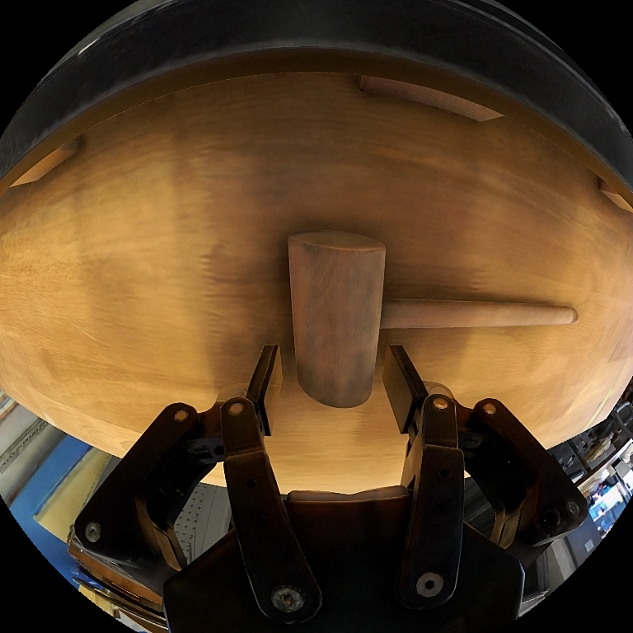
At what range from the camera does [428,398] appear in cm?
7.6

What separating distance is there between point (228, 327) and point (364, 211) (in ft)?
0.272

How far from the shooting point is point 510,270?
105 millimetres

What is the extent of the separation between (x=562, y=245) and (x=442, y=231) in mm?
95

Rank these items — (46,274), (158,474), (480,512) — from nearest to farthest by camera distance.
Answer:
1. (158,474)
2. (46,274)
3. (480,512)

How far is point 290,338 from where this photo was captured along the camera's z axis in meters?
0.121

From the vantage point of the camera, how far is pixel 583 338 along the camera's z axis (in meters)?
0.127

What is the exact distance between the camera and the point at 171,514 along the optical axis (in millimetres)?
52

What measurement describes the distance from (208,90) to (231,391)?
12.7 centimetres

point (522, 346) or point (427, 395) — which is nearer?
point (427, 395)

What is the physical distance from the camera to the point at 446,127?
7.7 cm

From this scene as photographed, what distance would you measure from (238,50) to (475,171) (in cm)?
10.6

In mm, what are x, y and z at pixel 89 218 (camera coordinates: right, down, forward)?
(-125, -54, 89)

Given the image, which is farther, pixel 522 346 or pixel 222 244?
pixel 522 346

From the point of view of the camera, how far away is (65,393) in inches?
5.97

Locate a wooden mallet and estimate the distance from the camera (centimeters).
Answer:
[344, 309], 7.9 centimeters

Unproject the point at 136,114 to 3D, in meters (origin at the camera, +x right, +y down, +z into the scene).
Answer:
(-0.086, -0.096, 0.069)

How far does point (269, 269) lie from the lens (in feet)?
0.348
